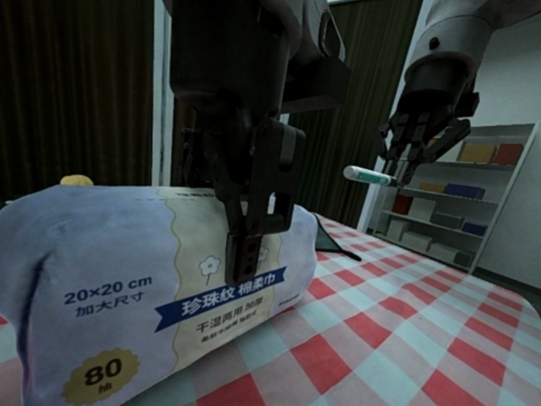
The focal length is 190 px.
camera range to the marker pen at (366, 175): 23.0cm
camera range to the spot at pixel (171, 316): 10.4cm
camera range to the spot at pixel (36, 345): 7.8cm
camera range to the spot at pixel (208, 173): 14.2cm
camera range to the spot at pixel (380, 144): 31.5cm
